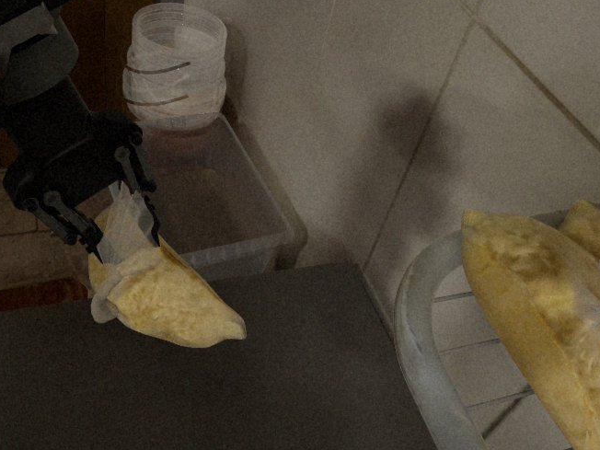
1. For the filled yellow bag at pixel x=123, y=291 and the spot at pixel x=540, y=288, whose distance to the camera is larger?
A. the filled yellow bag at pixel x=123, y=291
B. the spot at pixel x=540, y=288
A. the filled yellow bag at pixel x=123, y=291
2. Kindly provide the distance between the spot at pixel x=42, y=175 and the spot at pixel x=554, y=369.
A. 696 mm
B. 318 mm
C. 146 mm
B. 318 mm
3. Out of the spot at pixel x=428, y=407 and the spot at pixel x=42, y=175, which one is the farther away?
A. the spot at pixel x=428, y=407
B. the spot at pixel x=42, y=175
B. the spot at pixel x=42, y=175
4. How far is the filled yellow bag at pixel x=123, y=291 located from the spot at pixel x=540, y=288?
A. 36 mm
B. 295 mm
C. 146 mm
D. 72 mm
B. 295 mm
